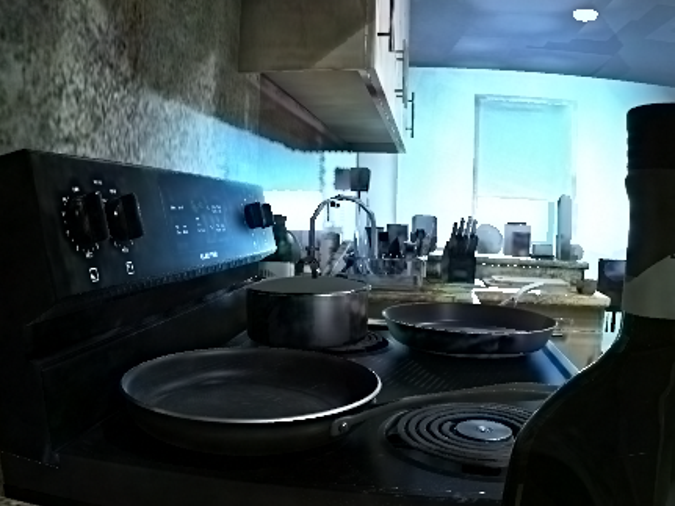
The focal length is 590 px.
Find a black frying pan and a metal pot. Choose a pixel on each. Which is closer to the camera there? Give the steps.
Black frying pan: at (285, 411), depth ~ 63.5 cm
Metal pot: at (292, 321), depth ~ 93.2 cm
Compare the depths: 63.5 < 93.2
Answer: black frying pan
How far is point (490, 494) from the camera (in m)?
0.458
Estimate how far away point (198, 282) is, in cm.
89.4
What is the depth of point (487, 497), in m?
0.452
